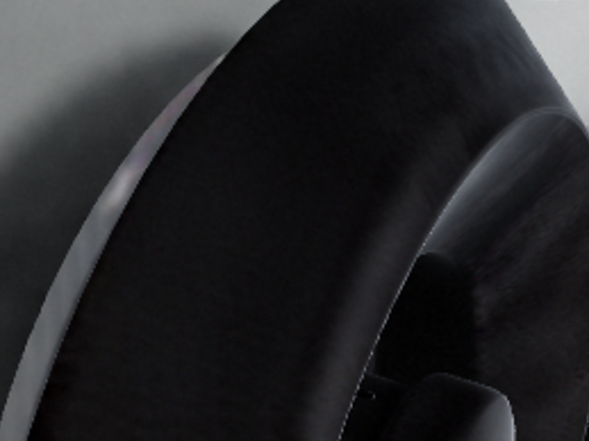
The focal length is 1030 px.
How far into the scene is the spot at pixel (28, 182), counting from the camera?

It's about 12.9 centimeters away.

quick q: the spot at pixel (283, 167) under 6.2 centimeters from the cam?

no

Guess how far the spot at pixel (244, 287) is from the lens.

I'd say 9.1 centimeters.

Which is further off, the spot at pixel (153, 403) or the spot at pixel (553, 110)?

The farther one is the spot at pixel (553, 110).

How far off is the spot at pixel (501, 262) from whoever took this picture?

About 15.5 centimeters from the camera.

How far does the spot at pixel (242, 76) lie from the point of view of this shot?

Estimated at 9.6 centimeters.

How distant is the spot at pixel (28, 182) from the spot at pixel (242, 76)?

It's about 4.4 centimeters.

